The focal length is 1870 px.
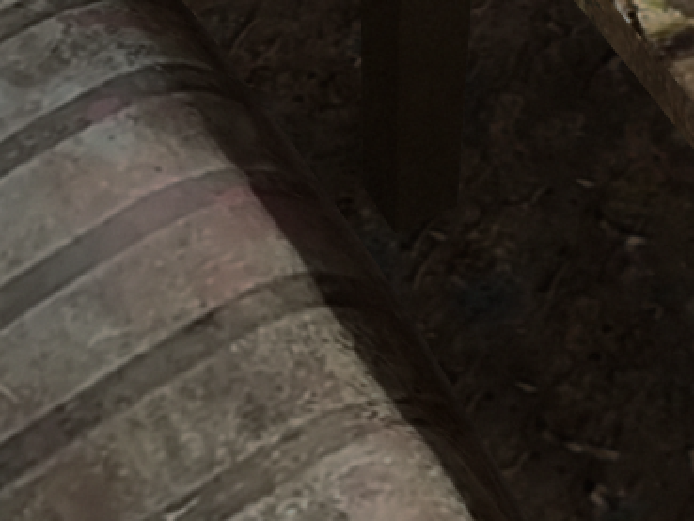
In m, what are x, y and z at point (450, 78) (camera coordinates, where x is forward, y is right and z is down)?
(0.930, 0.051, -0.090)

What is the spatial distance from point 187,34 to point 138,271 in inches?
4.08

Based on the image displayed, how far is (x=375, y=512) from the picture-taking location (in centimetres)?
46.8

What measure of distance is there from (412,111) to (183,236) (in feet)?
1.398

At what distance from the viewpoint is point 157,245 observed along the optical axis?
52.3 cm

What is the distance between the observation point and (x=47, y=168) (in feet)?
1.777

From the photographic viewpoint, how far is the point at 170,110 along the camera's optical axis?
552 mm

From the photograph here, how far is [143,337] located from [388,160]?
48.0 centimetres

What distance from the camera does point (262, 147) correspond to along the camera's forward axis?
0.565m

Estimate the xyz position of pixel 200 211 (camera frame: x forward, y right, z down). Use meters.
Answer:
(0.528, -0.042, -0.014)

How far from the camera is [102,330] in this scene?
0.513m

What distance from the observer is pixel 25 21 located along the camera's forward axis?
0.571m

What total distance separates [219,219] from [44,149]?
0.197ft

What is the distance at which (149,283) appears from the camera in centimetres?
51.7

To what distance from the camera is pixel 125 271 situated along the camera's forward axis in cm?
52.0

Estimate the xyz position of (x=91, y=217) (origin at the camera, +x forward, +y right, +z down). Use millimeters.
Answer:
(531, -73, -12)
